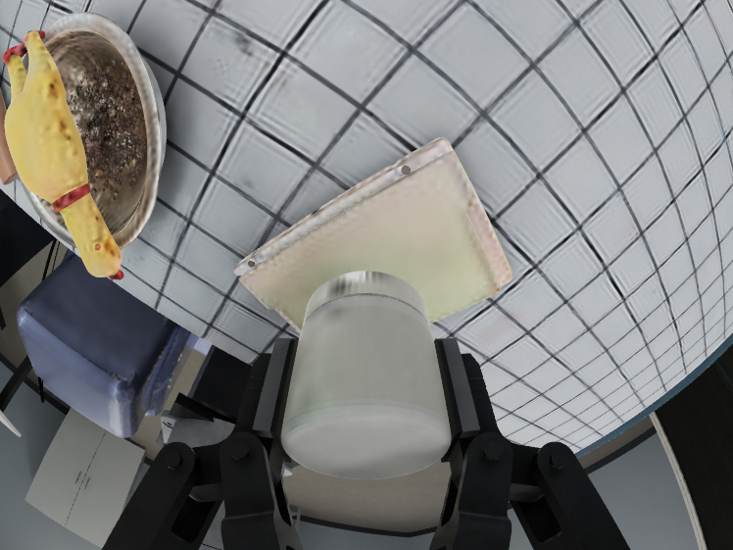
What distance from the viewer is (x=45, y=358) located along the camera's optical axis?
0.822ft

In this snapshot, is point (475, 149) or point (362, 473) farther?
point (475, 149)

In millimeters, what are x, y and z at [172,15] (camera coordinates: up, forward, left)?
(135, 108, 100)

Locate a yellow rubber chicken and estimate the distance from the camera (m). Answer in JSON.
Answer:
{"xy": [34, 121], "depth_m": 0.073}

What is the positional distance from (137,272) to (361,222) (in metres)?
0.177

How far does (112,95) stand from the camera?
0.404 ft

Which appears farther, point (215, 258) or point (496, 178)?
point (215, 258)

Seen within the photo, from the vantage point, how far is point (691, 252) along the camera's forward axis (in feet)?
0.562

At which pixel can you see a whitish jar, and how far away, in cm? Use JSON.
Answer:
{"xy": [365, 430], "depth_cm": 6.9}

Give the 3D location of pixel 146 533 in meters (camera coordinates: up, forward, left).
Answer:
(-0.061, 0.046, 0.051)

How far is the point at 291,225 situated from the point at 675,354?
42.3 cm

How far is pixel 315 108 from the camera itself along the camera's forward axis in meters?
0.141

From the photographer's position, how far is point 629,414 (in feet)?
1.029

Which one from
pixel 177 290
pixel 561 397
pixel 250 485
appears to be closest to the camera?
pixel 250 485

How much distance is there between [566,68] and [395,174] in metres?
0.110

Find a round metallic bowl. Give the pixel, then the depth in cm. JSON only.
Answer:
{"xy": [92, 51], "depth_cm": 9.7}

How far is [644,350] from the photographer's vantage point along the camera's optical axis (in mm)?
237

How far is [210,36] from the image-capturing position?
11.7 cm

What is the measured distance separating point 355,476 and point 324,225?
0.390 feet

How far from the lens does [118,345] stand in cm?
30.2
